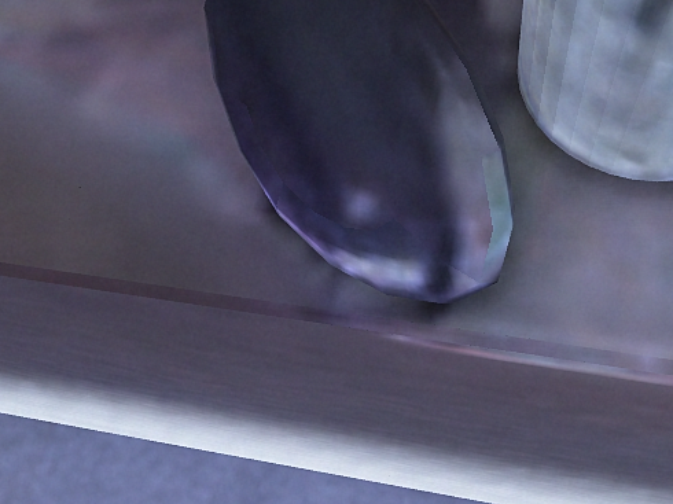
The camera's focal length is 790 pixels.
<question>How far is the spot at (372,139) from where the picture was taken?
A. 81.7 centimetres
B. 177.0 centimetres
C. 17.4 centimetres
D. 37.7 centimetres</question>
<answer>C.</answer>
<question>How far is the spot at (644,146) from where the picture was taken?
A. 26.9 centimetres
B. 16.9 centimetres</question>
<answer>B.</answer>
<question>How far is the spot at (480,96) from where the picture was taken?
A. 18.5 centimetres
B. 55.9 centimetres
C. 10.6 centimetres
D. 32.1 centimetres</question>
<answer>A.</answer>
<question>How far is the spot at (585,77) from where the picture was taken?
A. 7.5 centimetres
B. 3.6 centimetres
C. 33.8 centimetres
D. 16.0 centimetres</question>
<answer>D.</answer>
